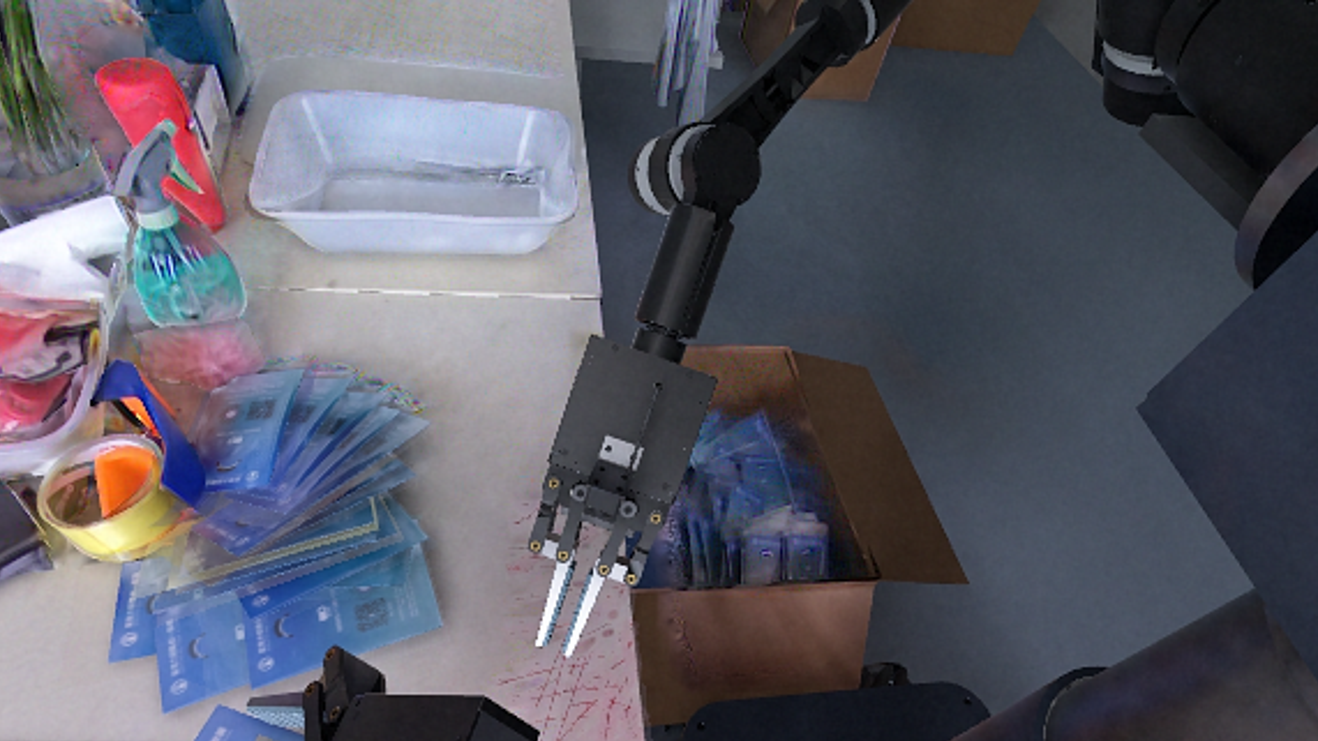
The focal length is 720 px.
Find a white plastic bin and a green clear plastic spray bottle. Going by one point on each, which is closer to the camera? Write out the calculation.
White plastic bin: pixel (386, 192), depth ~ 88.8 cm
Green clear plastic spray bottle: pixel (169, 268), depth ~ 65.0 cm
Compare the depths: 65.0 < 88.8
Answer: green clear plastic spray bottle
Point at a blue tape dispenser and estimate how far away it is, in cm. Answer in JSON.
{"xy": [185, 476], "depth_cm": 57.2}
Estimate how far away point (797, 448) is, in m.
1.348
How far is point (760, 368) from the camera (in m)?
1.403
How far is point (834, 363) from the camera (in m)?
1.424
